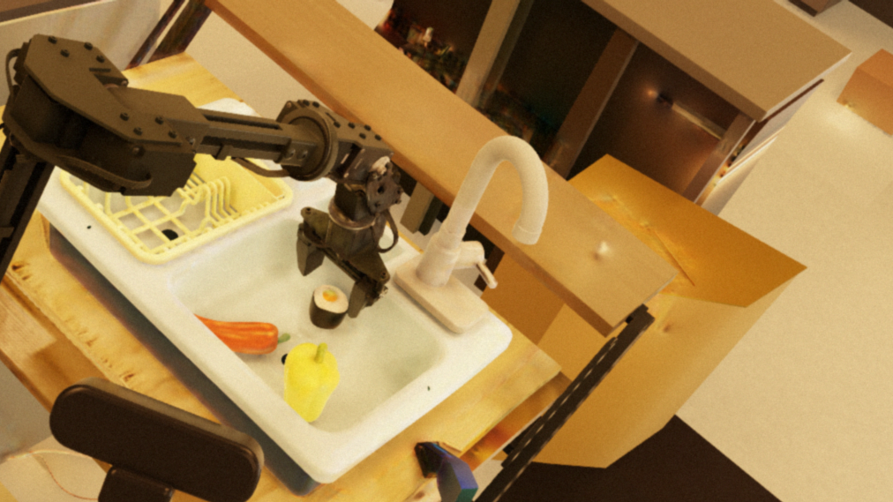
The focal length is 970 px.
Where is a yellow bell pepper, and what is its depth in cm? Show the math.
Pixel: (311, 367)
Endpoints: (284, 382), (338, 382)
Size in pixels = 338 - 284 = 54 px
Actual size ≈ 4.4 cm
Depth = focal length · actual size / size in pixels = 970 · 4.4 / 54 = 79.0 cm
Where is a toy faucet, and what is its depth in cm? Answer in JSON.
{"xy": [425, 270], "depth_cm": 86.8}
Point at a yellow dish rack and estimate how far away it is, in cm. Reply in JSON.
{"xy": [236, 192], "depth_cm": 92.6}
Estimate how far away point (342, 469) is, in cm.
72.9
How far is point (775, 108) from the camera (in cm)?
167.6
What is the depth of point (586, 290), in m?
0.96
